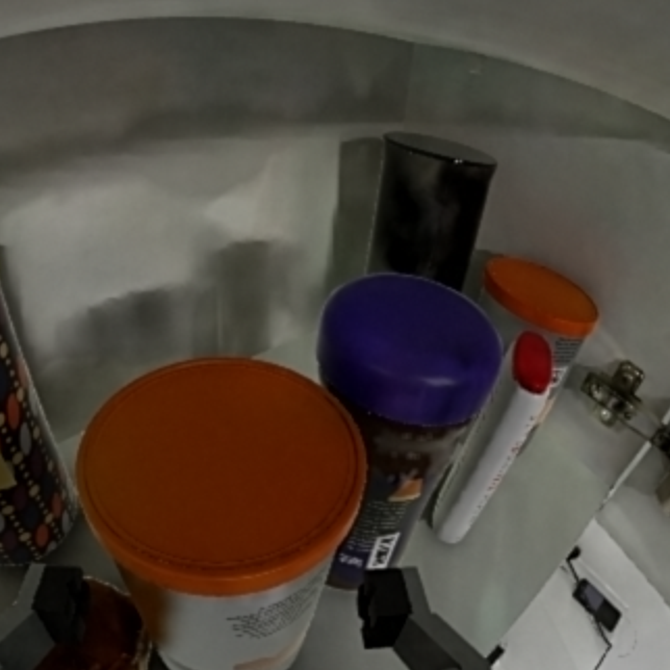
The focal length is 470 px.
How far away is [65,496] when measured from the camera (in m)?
0.208

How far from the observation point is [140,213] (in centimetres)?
23.8

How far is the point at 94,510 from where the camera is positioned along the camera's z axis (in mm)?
92

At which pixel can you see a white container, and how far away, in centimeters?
(485, 460), 20.9 centimeters

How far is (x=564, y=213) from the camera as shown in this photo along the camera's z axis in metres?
0.285

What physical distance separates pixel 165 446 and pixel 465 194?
21.9 centimetres

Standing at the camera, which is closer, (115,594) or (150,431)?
(150,431)

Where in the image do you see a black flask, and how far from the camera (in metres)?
(415, 236), 0.276 metres

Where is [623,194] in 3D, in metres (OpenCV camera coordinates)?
(0.178, -0.094, 0.250)

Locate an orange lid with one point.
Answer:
(202,481)

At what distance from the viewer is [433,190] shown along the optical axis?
0.259 m

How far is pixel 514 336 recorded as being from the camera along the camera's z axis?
26.0 centimetres

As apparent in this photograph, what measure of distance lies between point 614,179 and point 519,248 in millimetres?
88

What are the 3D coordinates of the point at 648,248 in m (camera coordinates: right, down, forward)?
(0.193, -0.063, 0.249)

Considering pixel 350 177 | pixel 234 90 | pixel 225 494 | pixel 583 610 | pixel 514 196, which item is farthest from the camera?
pixel 583 610

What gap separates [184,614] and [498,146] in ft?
1.068

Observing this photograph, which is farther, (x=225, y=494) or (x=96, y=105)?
(x=96, y=105)

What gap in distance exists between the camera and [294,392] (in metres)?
0.137

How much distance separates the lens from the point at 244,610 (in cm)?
9.9

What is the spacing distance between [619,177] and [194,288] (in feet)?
0.902
